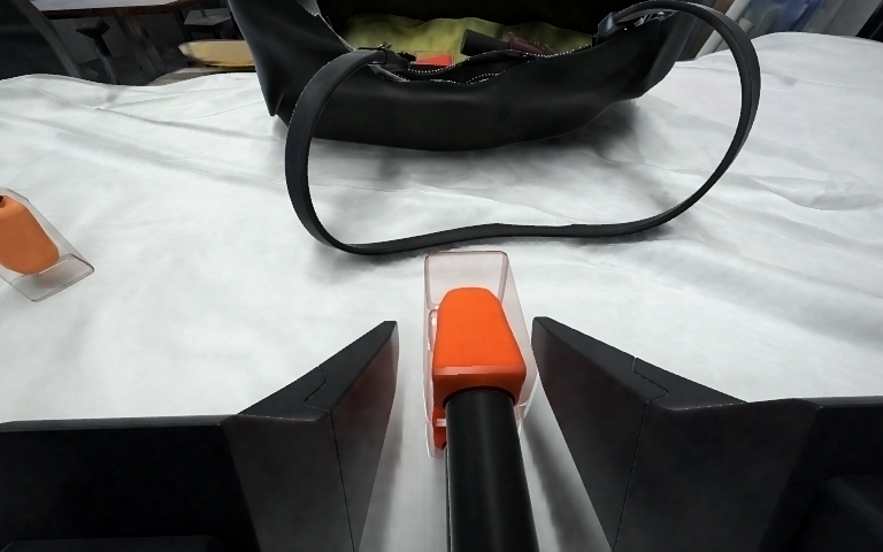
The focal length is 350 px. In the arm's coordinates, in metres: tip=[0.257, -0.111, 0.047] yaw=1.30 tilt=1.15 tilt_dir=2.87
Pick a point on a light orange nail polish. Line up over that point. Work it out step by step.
Light orange nail polish: at (39, 258)
Spot straight below the gripper: (464, 344)
Error right in the picture ≈ -0.194 m
Error up in the picture ≈ 0.061 m
Picture right, in the arm's axes = (cos(yaw), sin(yaw)) = (cos(1.30), sin(1.30)) = (0.267, 0.964)
Picture up, in the arm's axes = (-sin(yaw), cos(yaw)) = (-0.964, 0.267)
Move = error right · picture right + error up · picture up = -0.194 · (0.267, 0.964) + 0.061 · (-0.964, 0.267) = (-0.111, -0.171) m
New position = tip + move = (0.257, -0.111) + (-0.111, -0.171) = (0.146, -0.282) m
Length of the move = √((-0.111)² + (-0.171)²) = 0.204 m
Already lined up (within 0.02 m)? 0.204 ≥ 0.02, so no
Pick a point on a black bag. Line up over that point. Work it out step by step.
Black bag: at (465, 114)
Spot straight below the gripper: (464, 344)
Error right in the picture ≈ 0.013 m
Error up in the picture ≈ 0.185 m
Picture right, in the arm's axes = (cos(yaw), sin(yaw)) = (cos(1.30), sin(1.30)) = (0.267, 0.964)
Picture up, in the arm's axes = (-sin(yaw), cos(yaw)) = (-0.964, 0.267)
Move = error right · picture right + error up · picture up = 0.013 · (0.267, 0.964) + 0.185 · (-0.964, 0.267) = (-0.175, 0.062) m
New position = tip + move = (0.257, -0.111) + (-0.175, 0.062) = (0.082, -0.049) m
Length of the move = √((-0.175)² + 0.062²) = 0.186 m
Already lined up (within 0.02 m)? 0.186 ≥ 0.02, so no
